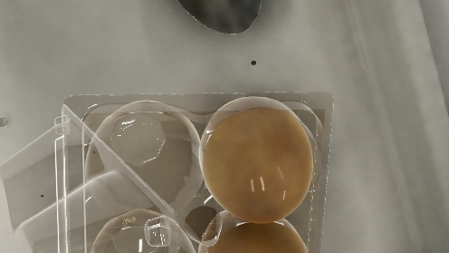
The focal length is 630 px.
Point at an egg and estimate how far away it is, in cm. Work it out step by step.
Position in the image: (257, 142)
Endpoints: (257, 108), (257, 222)
Span in the image = 222 − 108 = 114 px
Real span ≈ 4.4 cm
Depth = focal length × real span ÷ span in the image = 630 × 4.4 ÷ 114 = 24.3 cm
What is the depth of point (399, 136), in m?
0.29
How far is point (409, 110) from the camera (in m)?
0.28
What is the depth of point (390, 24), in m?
0.27
